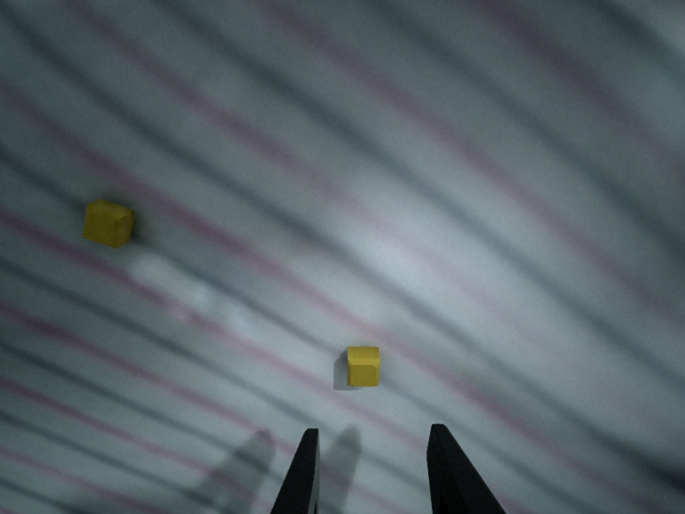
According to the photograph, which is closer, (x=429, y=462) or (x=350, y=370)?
(x=429, y=462)

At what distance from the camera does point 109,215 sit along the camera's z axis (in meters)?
0.113

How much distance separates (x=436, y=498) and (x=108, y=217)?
10.9 cm

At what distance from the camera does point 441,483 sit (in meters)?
0.094

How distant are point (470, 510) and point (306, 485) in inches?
1.26

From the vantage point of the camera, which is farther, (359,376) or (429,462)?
(359,376)

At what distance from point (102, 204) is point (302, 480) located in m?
0.089

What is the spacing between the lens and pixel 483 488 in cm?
8.2

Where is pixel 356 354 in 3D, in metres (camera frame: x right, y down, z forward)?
(0.004, 0.030, 0.130)

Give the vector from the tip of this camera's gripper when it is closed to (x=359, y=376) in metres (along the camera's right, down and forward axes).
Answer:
(-0.003, -0.011, 0.019)

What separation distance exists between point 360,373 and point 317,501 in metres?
0.038

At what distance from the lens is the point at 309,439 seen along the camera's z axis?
101 mm

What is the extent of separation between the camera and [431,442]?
0.105 metres

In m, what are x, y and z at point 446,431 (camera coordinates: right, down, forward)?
(0.025, 0.041, 0.100)

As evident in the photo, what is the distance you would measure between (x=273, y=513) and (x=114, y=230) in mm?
81

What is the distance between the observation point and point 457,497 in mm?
82

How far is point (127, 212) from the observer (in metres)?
0.117

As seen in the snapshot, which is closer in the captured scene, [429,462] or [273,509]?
[273,509]

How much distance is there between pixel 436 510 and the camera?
0.325ft

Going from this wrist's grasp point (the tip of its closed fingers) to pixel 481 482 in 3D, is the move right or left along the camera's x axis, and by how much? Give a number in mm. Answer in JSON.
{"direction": "right", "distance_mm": 19}

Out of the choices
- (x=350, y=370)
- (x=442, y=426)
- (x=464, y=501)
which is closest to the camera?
(x=464, y=501)

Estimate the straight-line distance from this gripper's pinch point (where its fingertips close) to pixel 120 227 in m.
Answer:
0.088

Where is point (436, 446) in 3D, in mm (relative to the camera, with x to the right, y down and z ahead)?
(22, 44, 99)

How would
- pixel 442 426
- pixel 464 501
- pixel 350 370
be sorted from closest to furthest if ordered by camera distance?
pixel 464 501
pixel 442 426
pixel 350 370

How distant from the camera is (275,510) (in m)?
0.080

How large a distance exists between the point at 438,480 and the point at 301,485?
0.033 metres

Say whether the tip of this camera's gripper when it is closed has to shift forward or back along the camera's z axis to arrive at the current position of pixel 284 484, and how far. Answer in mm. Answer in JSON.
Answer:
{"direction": "back", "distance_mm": 23}
